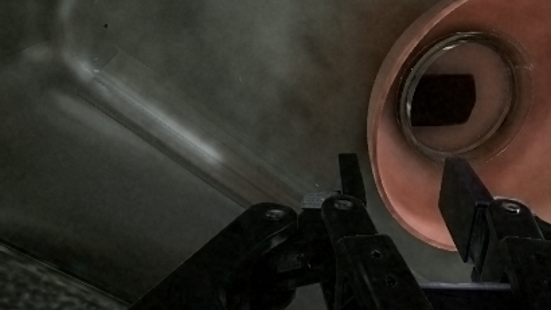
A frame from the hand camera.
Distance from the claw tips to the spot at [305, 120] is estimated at 132mm.
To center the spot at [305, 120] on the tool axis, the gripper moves 38mm left and 19mm down.
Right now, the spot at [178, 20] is 159mm from the gripper tips.
